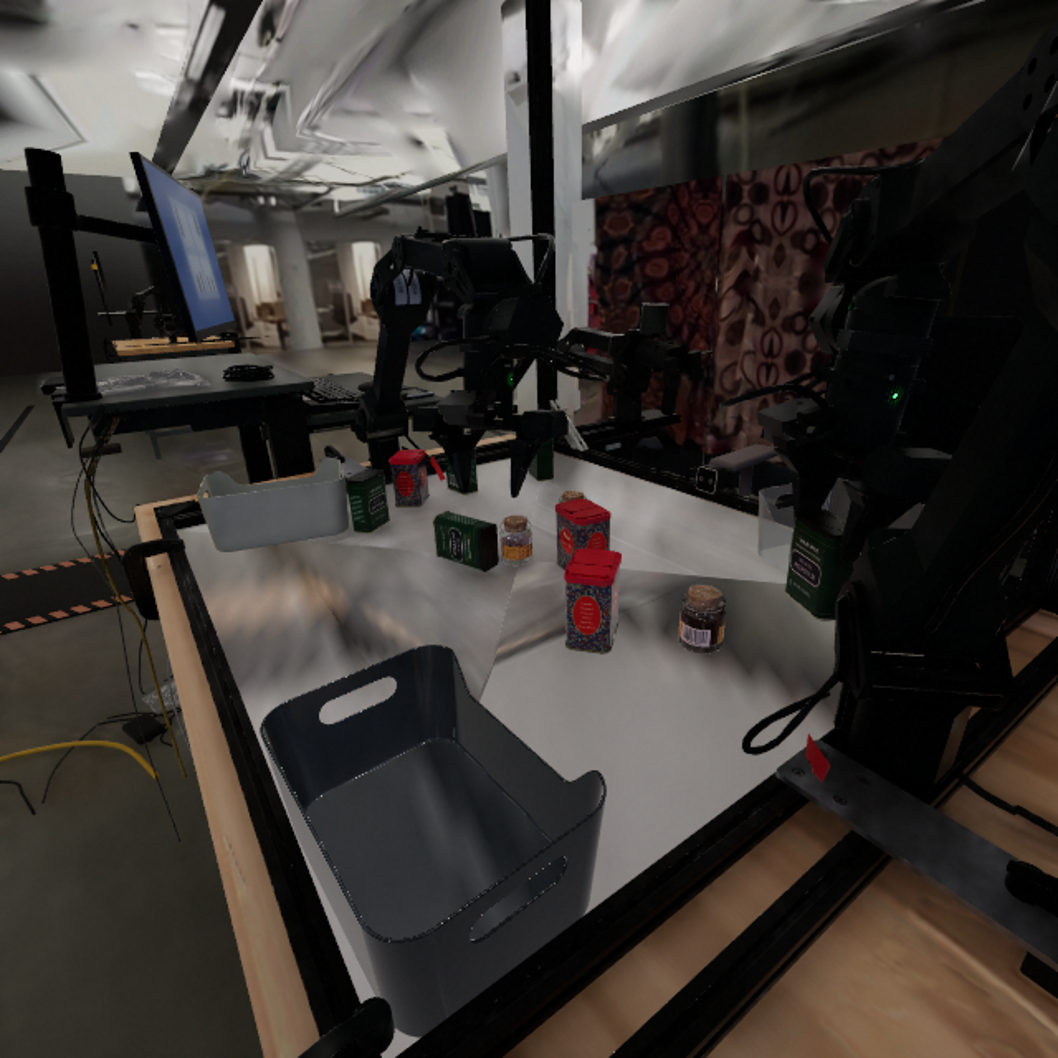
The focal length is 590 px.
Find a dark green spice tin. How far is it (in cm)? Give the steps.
Location: (457, 534)
Edge pixels: (433, 532), (497, 549)
Apparent size = √((497 − 433)² + (549 − 532)²) = 66 px
True size ≈ 8.8 cm
Distance from the camera = focal length × true size ÷ apparent size = 590 × 8.8 ÷ 66 = 78.7 cm
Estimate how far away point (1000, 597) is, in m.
0.34
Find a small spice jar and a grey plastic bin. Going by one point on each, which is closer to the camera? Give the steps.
Small spice jar: at (711, 615), depth ≈ 54.4 cm
Grey plastic bin: at (384, 830), depth ≈ 38.7 cm
Depths: 38.7 < 54.4
Closer to the camera: grey plastic bin
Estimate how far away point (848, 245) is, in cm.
43.6
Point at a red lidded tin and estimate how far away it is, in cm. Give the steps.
Location: (602, 569)
Edge pixels: (590, 652), (593, 548)
Apparent size = √((593 − 590)² + (652 − 548)²) = 104 px
True size ≈ 10.1 cm
Distance from the camera = focal length × true size ÷ apparent size = 590 × 10.1 ÷ 104 = 57.3 cm
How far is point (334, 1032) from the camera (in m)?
0.25
